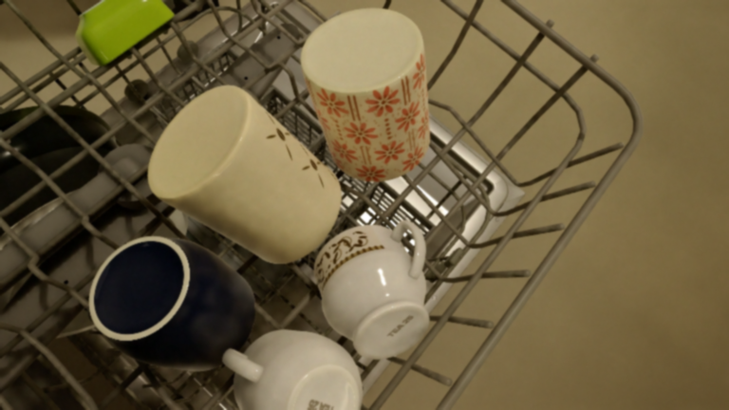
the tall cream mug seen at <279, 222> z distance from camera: 10.8 in.
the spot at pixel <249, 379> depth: 9.6 in.
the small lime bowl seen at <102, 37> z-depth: 12.8 in.
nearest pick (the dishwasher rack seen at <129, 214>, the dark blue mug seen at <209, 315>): The dark blue mug.
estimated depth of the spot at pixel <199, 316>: 9.5 in.
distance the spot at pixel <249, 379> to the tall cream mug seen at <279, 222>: 3.5 in.
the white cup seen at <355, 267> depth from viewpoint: 10.5 in.
